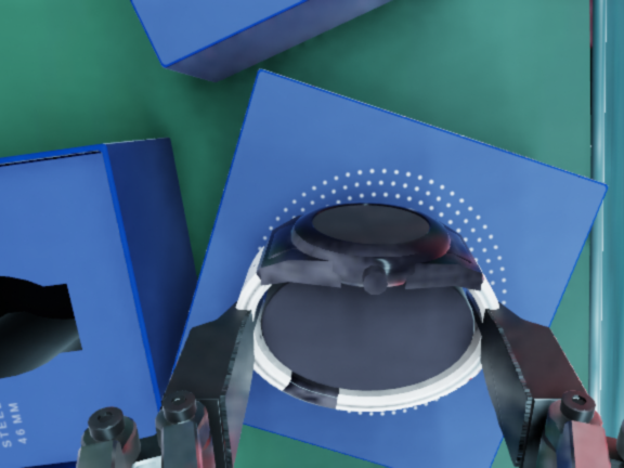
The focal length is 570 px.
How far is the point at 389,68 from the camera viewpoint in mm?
260

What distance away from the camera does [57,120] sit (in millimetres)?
273

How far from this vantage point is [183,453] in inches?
3.75

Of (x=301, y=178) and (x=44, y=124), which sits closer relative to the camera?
(x=301, y=178)

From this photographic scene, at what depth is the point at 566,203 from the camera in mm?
191

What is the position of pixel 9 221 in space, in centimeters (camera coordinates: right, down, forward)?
(-10.8, -0.4, 20.9)

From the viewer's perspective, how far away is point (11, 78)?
0.27m

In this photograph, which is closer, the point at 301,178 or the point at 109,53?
the point at 301,178

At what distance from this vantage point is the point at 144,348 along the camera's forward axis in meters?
0.21

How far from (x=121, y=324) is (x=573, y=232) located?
0.543 feet

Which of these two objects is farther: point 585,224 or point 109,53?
point 109,53

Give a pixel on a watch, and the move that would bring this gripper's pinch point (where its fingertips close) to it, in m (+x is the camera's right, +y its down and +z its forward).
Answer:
(395, 308), offset (0.006, 0.003, -0.025)

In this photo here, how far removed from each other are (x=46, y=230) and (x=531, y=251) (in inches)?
6.78

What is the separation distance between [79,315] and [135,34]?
130mm

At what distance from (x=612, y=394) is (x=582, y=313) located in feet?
0.17

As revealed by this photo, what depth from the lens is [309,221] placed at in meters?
0.15

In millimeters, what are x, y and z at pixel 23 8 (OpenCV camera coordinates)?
(-130, -102, 264)

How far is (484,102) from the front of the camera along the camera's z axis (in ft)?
0.85
